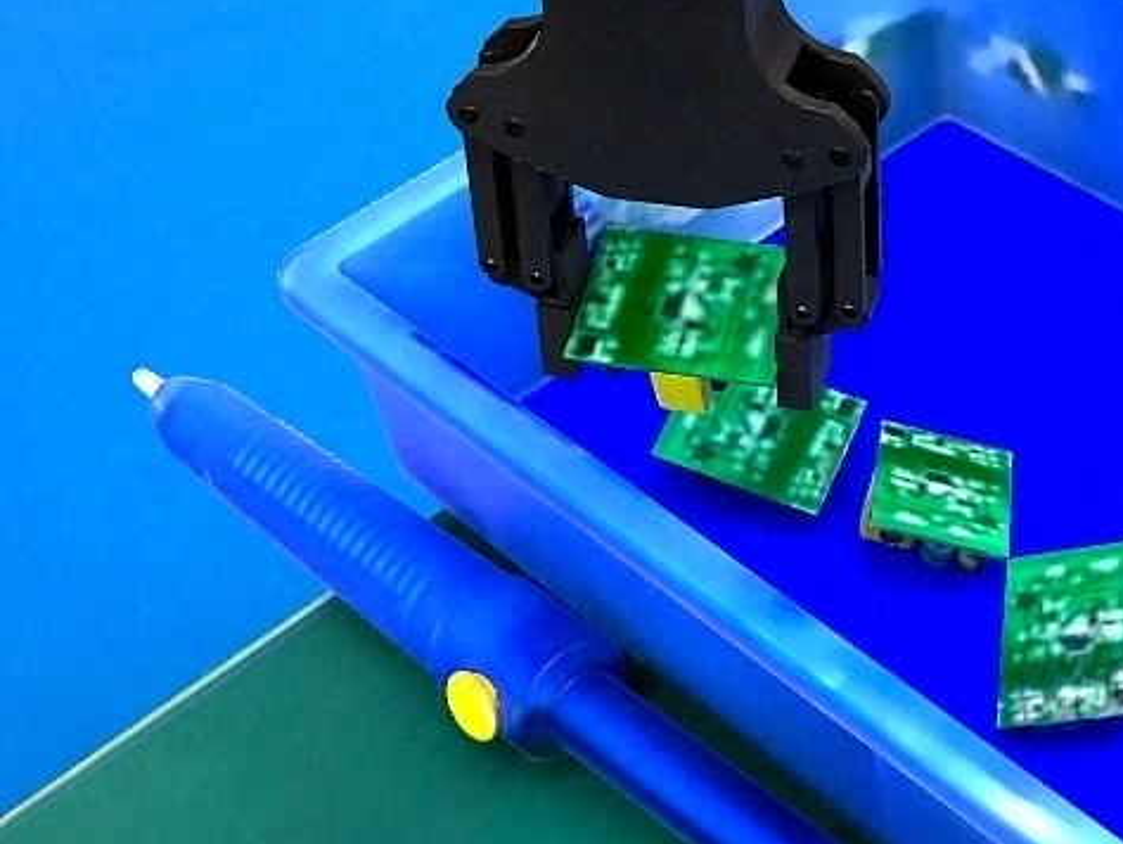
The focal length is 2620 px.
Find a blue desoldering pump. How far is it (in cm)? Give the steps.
Position in the image: (482, 634)
Edge pixels: (540, 760), (618, 652)
Span in the image = √((618 − 540)² + (760 − 652)²) = 133 px
Physical span ≈ 3.2 cm
Distance from the camera = focal length × physical span / span in the image = 2620 × 3.2 / 133 = 63.0 cm
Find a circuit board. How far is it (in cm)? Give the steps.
Position in the image: (726, 302)
Edge pixels: (665, 407), (686, 235)
Span in the image = √((686 − 665)² + (407 − 235)²) = 173 px
Physical span ≈ 3.9 cm
Distance from the camera = focal length × physical span / span in the image = 2620 × 3.9 / 173 = 59.1 cm
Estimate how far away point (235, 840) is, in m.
0.64
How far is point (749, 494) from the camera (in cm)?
70.6
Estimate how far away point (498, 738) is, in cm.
65.3
